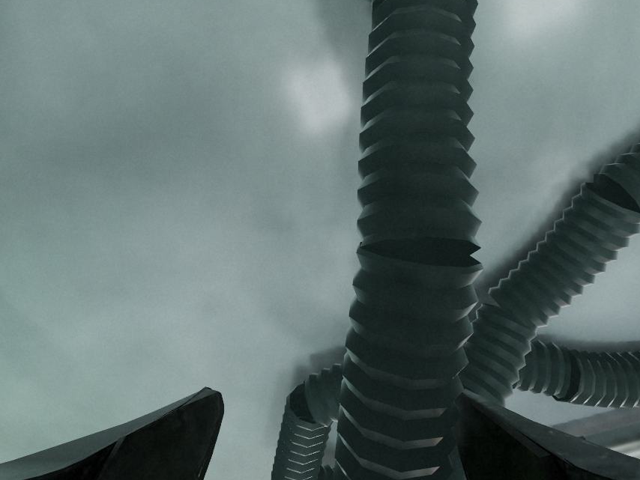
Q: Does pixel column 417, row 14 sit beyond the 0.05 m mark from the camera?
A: Yep.
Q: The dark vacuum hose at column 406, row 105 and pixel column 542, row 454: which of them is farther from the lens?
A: The dark vacuum hose at column 406, row 105.
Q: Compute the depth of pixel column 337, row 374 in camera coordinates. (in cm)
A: 25.5 cm.
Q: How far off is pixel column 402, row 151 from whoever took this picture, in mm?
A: 96 mm.
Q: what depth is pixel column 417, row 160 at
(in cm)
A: 9.5 cm.
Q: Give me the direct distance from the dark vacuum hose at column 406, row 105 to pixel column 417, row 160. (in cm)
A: 1.8 cm.
